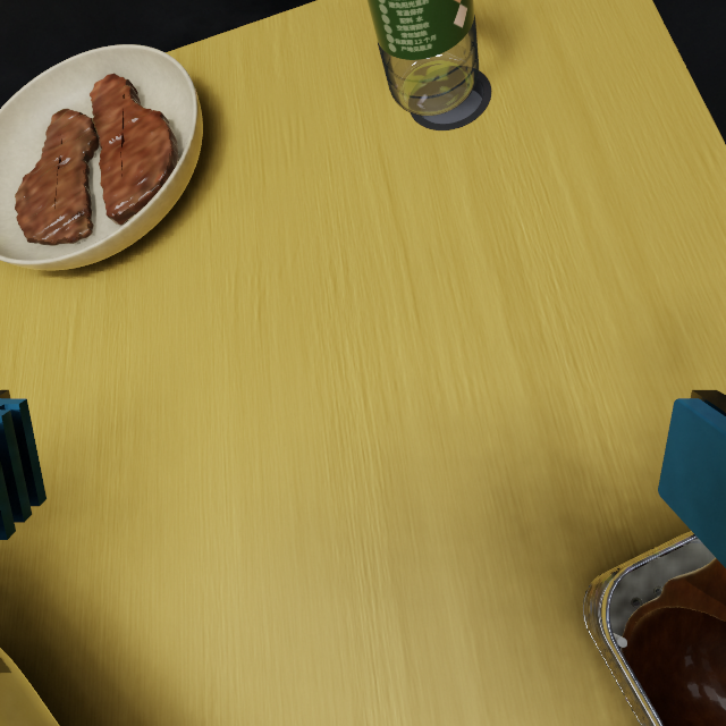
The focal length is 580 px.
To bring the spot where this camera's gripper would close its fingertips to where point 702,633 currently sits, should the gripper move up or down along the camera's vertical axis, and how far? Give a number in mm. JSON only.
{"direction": "down", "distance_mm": 101}

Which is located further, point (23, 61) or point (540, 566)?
point (23, 61)

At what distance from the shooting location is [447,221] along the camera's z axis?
0.38m

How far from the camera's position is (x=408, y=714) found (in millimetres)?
280

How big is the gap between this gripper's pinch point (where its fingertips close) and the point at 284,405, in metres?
0.28

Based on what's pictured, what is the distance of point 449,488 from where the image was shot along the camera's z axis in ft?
1.03

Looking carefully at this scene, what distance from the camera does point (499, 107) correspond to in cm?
40.1

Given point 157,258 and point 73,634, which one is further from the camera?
point 157,258

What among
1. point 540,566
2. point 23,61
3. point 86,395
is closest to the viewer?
point 540,566

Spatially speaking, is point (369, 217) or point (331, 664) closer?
point (331, 664)

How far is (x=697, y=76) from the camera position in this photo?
0.83 m

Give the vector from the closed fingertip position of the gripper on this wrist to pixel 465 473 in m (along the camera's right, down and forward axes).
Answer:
(0.058, 0.048, 0.231)

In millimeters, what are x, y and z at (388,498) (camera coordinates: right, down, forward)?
(14, 75, 321)

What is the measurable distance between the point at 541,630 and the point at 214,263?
30.8 centimetres

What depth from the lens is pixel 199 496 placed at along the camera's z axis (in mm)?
350

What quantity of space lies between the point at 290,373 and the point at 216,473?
0.08 meters

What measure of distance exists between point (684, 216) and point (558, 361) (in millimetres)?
116

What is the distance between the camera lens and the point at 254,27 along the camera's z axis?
0.50 metres

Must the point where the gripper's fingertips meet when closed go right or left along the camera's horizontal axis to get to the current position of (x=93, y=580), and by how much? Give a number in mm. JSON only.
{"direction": "left", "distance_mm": 160}

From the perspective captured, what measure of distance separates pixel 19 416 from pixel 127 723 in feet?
1.01

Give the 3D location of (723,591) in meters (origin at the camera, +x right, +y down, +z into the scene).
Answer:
(0.118, 0.075, 0.190)

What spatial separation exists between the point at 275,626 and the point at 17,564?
0.18 m

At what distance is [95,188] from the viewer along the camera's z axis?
1.516 ft

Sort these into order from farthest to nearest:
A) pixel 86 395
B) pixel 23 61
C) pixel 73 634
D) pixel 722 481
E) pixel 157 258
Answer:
pixel 23 61
pixel 157 258
pixel 86 395
pixel 73 634
pixel 722 481

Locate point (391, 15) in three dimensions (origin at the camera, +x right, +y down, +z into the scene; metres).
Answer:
(0.017, -0.205, 0.341)

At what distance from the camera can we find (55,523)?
368 millimetres

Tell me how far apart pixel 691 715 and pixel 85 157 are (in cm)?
53.1
